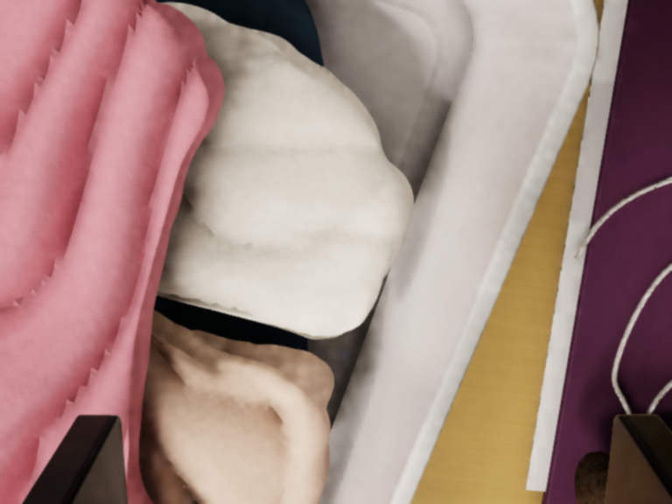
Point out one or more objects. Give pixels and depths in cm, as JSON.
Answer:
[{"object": "white cable", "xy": [619, 394], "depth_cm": 38.1}]

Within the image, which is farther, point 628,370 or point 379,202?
point 628,370

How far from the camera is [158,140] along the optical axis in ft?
0.830

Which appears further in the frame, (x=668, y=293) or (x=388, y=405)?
(x=668, y=293)

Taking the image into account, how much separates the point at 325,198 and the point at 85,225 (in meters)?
0.086

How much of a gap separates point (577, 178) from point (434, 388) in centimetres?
17.3

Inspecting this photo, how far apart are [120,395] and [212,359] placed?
52 millimetres

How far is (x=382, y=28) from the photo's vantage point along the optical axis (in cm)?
34.5

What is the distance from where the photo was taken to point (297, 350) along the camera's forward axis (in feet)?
1.063

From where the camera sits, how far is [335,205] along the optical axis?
0.969ft

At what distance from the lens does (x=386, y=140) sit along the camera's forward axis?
14.11 inches

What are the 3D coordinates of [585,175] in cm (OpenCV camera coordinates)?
(11.2, -3.4, 36.1)

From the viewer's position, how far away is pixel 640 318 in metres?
0.377

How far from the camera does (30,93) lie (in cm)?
25.2

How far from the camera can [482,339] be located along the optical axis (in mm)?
389

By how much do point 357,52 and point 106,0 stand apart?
0.439 ft

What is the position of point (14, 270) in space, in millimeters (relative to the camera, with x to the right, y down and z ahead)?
(-100, 6, 251)

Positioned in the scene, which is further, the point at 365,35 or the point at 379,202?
the point at 365,35
